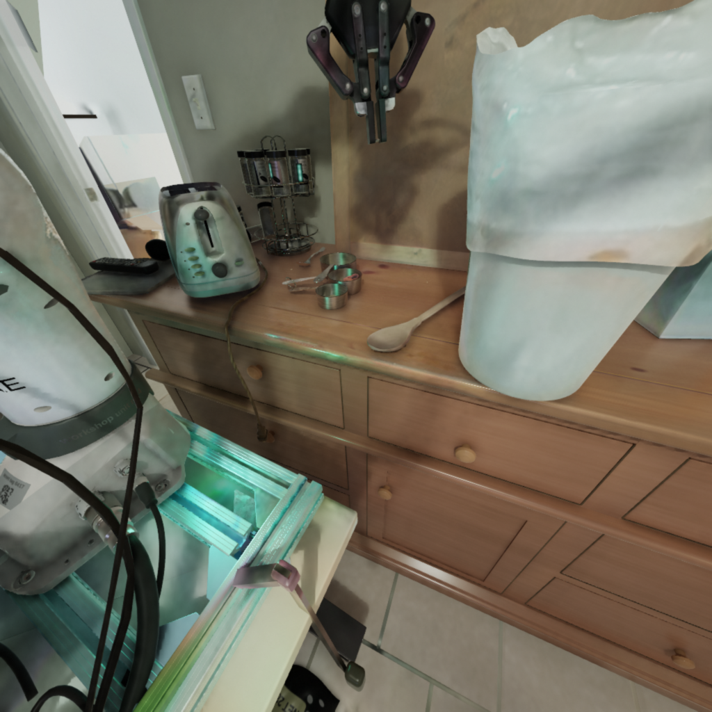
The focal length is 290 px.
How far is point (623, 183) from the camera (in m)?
0.209
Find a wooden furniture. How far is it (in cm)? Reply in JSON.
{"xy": [481, 430], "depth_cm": 50.7}
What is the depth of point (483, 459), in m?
0.546
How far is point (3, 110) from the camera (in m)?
1.082
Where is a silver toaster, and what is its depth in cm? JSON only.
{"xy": [199, 211], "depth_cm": 48.6}
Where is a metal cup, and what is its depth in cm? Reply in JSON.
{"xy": [326, 265], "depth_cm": 64.5}
